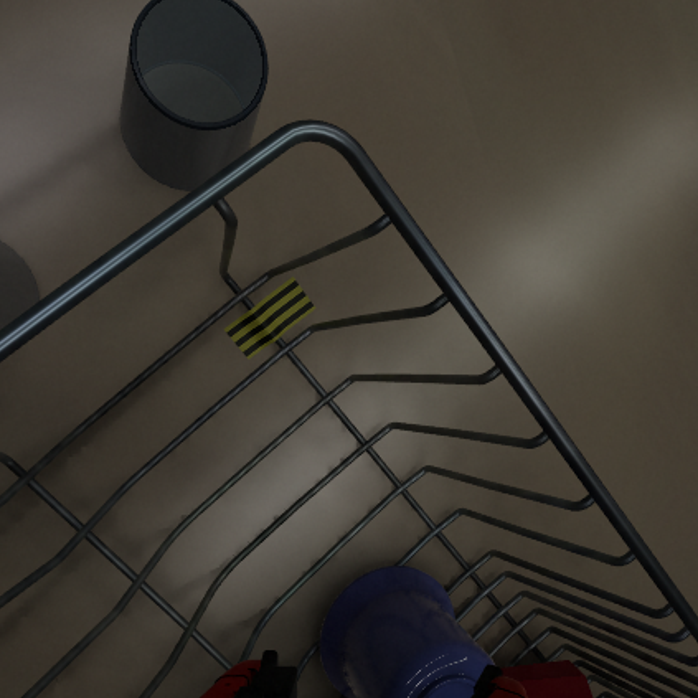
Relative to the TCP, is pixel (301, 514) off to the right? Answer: no
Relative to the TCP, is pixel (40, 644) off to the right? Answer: no
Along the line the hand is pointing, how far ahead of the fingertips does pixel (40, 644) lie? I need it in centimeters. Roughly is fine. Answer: 6 cm
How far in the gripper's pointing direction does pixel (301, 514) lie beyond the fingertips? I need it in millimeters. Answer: 91 mm
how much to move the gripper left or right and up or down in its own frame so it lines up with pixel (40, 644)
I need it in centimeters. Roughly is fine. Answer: 12 cm to the left, 3 cm down
